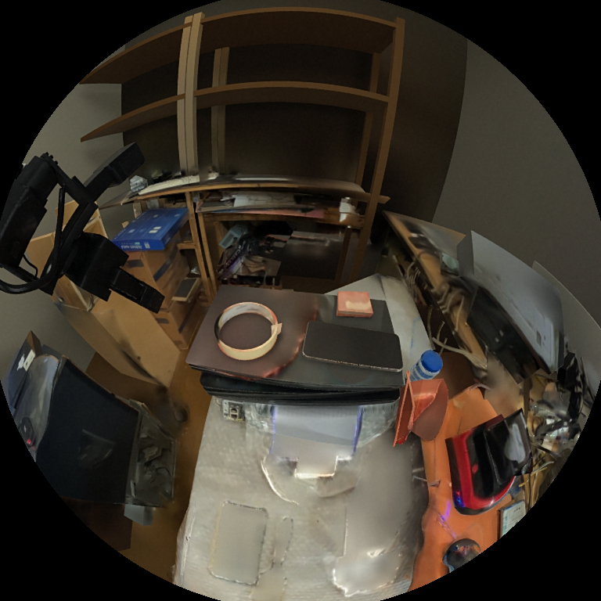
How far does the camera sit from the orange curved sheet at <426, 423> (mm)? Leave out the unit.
270
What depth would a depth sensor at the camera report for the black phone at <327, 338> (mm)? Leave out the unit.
330
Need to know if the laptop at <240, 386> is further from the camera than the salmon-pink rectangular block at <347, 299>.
No.
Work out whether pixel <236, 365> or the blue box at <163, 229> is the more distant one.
blue box at <163, 229>
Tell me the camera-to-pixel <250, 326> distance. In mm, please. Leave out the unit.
350
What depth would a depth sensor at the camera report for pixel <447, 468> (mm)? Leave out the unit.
202
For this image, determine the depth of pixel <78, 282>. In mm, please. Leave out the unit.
119
